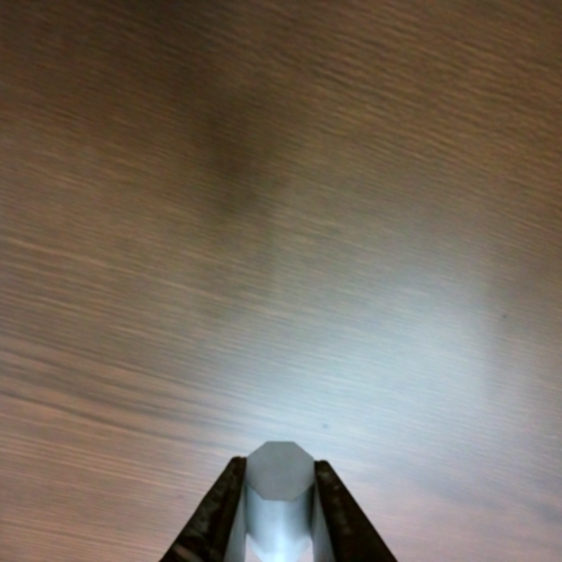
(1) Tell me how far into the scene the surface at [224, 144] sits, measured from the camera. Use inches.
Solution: Estimated at 4.8 inches.
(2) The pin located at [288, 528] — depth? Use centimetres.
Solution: I'd estimate 8.3 centimetres.
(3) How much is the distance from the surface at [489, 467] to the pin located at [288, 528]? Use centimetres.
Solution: 12.7 centimetres or so.
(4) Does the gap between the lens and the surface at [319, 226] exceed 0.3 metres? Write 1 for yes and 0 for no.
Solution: 0
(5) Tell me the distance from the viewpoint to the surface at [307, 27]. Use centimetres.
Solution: Depth: 11.0 centimetres.
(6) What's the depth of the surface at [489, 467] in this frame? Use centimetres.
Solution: About 17.3 centimetres from the camera.
